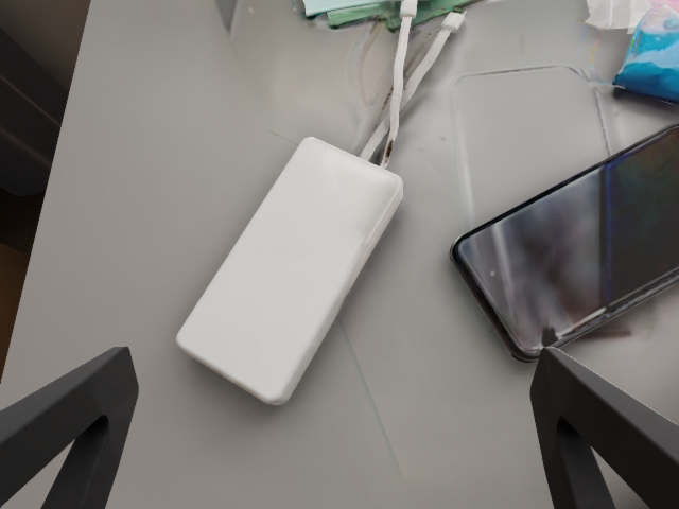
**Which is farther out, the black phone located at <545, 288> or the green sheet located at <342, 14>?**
The green sheet

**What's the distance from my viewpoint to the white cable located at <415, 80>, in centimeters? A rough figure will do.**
33 cm

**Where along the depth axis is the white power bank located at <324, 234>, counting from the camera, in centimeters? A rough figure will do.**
29 cm

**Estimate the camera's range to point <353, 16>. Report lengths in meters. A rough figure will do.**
0.36 m

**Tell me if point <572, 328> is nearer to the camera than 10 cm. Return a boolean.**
False

